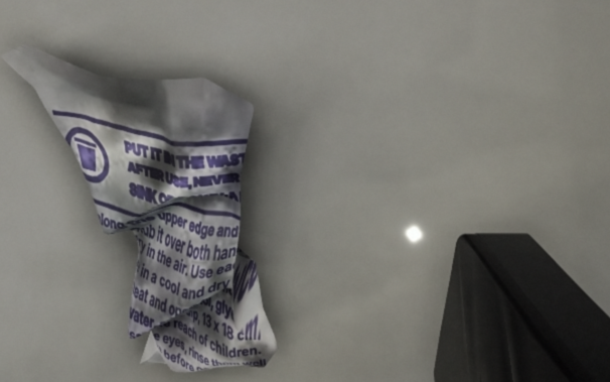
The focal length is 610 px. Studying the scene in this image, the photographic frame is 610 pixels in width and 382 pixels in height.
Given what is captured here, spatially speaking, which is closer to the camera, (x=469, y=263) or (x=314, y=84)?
(x=469, y=263)

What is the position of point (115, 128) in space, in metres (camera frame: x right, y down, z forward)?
(-0.026, -0.009, 0.082)

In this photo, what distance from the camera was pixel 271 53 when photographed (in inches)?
3.56

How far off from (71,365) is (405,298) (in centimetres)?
6.1

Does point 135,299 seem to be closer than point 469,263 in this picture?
No

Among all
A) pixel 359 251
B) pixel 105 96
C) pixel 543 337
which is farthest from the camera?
pixel 359 251

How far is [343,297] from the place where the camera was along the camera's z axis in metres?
0.106

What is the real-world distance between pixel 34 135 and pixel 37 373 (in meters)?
0.046

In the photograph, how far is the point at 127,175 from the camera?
82mm

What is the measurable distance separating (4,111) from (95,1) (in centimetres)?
2.2

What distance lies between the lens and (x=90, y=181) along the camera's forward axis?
0.276 feet

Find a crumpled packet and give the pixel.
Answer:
(188, 204)

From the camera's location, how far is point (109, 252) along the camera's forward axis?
0.099m

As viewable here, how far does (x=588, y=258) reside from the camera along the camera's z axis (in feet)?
0.354

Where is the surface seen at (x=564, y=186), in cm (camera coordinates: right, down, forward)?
(4.1, 0.0, 10.3)

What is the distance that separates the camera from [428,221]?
0.103 meters

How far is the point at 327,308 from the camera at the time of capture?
4.21 inches

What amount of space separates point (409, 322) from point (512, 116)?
0.039 metres
